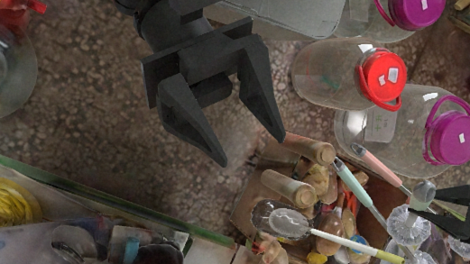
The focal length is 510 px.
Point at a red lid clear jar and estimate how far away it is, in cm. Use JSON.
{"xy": [323, 77], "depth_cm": 120.3}
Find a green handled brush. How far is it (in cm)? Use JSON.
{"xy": [412, 232], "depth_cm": 104.3}
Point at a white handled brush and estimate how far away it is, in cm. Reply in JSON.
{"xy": [267, 213], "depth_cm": 106.6}
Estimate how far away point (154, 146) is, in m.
1.27
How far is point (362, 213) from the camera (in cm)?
144.8
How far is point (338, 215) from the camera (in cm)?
131.8
